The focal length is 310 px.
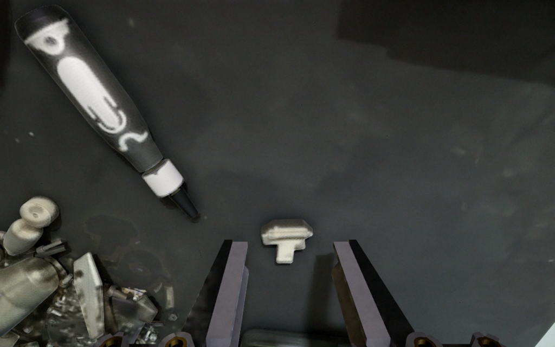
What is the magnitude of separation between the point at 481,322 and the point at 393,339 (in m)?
0.192

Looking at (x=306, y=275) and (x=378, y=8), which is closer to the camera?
(x=378, y=8)

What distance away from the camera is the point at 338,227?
193 millimetres

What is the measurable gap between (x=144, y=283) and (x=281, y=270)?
0.316 ft

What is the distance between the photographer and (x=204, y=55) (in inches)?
5.78

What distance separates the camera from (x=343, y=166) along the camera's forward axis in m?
0.174

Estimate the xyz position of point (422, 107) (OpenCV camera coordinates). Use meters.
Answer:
(0.074, -0.034, 0.158)

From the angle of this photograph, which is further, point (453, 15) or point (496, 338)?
point (453, 15)

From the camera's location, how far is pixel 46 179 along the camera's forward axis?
0.177m

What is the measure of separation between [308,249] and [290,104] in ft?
0.316

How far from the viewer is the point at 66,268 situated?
208mm

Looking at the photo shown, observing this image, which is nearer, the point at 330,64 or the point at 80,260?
the point at 330,64

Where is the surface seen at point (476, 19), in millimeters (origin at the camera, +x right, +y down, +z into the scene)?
(90, -70, 140)

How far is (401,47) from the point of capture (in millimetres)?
145

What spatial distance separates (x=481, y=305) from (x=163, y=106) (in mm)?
254

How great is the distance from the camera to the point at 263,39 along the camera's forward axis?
144 mm

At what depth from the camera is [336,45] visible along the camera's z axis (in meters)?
0.145
